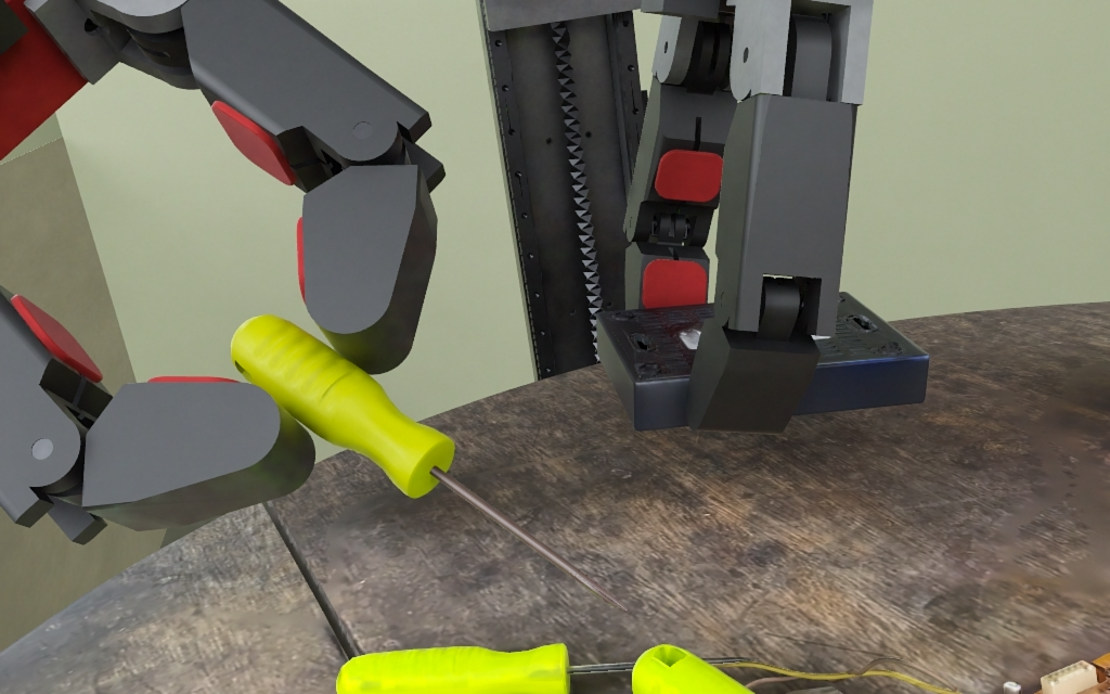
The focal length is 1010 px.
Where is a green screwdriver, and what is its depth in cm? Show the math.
Position in the image: (285, 346)
Endpoints: (239, 327), (609, 604)
Apparent size = √((609 − 239)² + (604 − 327)²) = 462 px
Physical size ≈ 14.2 cm
Distance from the camera = focal length × physical size ÷ apparent size = 1010 × 14.2 ÷ 462 = 31.0 cm
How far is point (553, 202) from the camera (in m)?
1.009
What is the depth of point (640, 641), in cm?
39.0
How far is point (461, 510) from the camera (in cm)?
50.6
